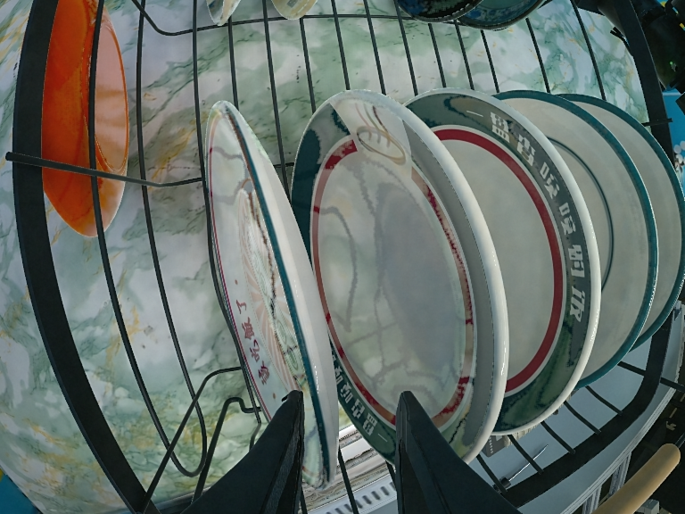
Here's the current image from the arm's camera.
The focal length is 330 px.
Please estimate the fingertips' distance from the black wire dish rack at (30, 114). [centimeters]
14.5 centimeters

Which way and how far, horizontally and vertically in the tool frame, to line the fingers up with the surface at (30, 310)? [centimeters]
28.0 centimeters left, 4.2 centimeters down

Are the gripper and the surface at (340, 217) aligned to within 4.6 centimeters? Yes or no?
yes

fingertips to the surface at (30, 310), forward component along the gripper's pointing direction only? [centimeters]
8.0 centimeters

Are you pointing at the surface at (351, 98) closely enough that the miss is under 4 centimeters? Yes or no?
no

